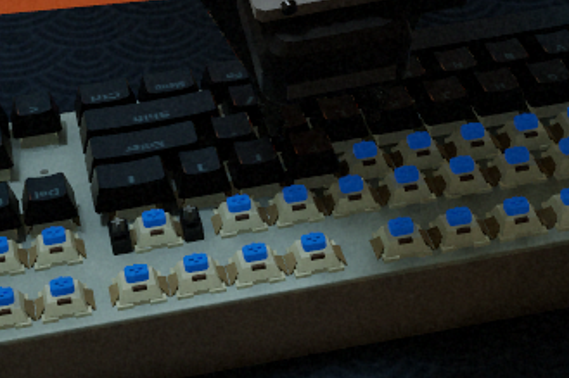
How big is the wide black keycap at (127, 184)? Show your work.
Real size: about 2.8 cm
Edge pixels: (91, 191), (170, 177)
Apparent size = sqrt((170 - 91)^2 + (191 - 177)^2) = 80 px
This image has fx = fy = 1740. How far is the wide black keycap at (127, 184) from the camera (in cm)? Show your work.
Depth = focal length * real size / apparent size = 1740 * 2.8 / 80 = 60.9 cm
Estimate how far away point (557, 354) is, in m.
0.561
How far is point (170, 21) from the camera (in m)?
0.709
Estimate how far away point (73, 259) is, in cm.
56.6
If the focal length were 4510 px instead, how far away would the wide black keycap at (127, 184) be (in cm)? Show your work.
Depth = focal length * real size / apparent size = 4510 * 2.8 / 80 = 157.8 cm
